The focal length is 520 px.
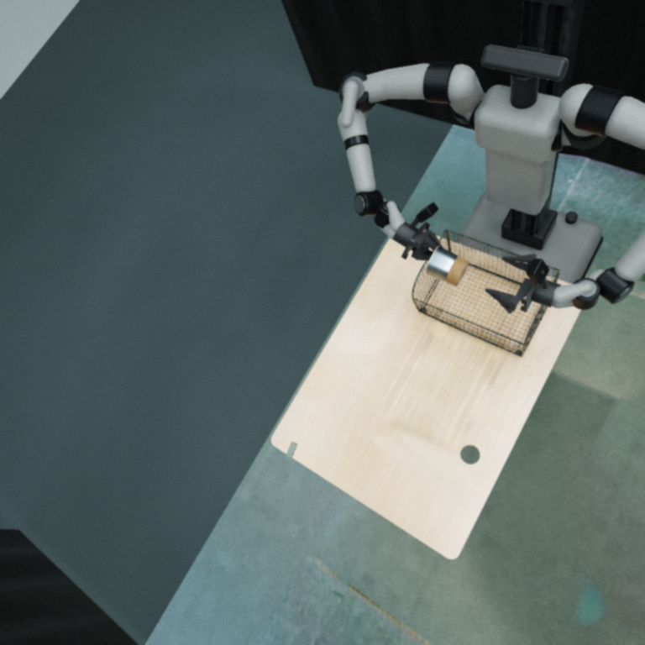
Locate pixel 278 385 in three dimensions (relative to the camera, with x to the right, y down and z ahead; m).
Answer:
(-0.190, 0.273, 2.245)

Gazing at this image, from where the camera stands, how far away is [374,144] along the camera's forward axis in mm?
2566

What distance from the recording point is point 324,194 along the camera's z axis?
2544mm

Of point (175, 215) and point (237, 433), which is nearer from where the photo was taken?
point (237, 433)

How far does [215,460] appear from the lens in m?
2.205

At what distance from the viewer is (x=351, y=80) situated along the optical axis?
4.357ft

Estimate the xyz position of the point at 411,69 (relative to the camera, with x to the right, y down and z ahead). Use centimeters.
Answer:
(21.4, -60.6, 125.0)

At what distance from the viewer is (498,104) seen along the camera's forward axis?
124.1cm

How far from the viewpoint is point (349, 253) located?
7.815ft

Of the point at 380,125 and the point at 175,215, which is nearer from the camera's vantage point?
the point at 380,125

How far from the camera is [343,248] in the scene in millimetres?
2401

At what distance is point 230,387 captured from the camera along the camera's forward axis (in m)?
2.310

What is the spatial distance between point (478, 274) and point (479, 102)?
0.473m

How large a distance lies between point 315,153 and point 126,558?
205.6 centimetres

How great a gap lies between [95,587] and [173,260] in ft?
4.957

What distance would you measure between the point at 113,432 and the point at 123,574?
0.609 metres

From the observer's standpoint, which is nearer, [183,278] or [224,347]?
[224,347]
